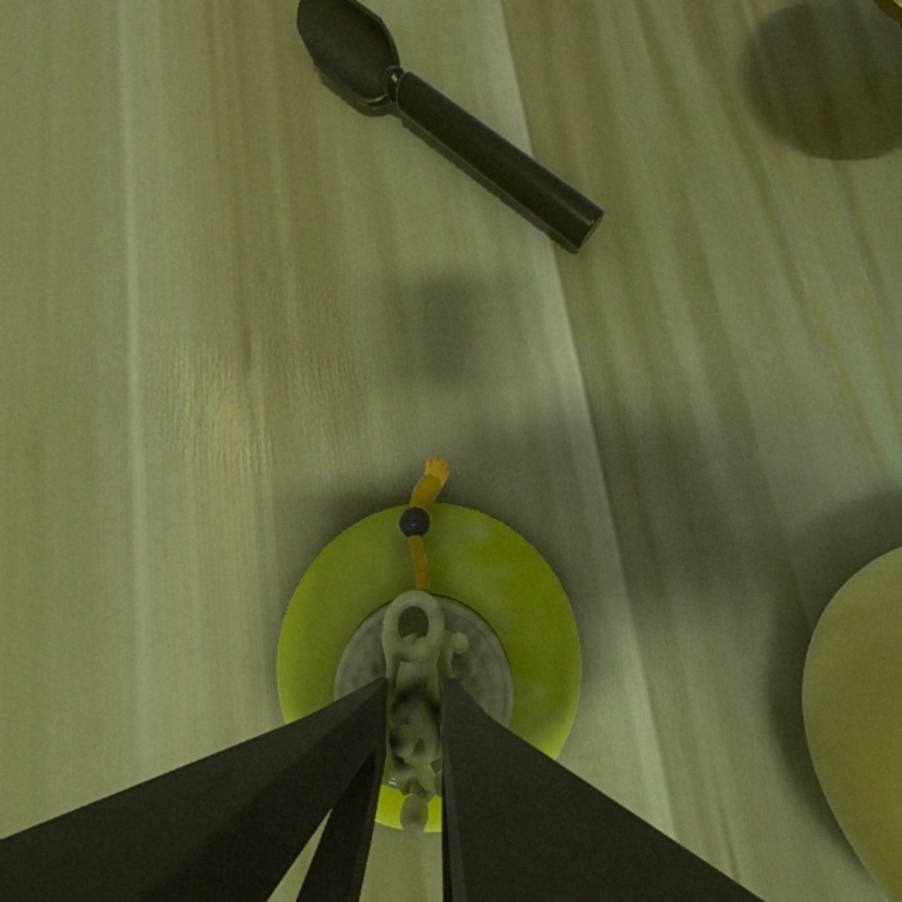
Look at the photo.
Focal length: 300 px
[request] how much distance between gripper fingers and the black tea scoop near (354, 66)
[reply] About 230 millimetres from the black tea scoop.
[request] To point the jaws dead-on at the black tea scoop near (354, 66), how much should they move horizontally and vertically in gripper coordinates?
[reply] It's 31 millimetres to the left and 227 millimetres up in the gripper's frame.
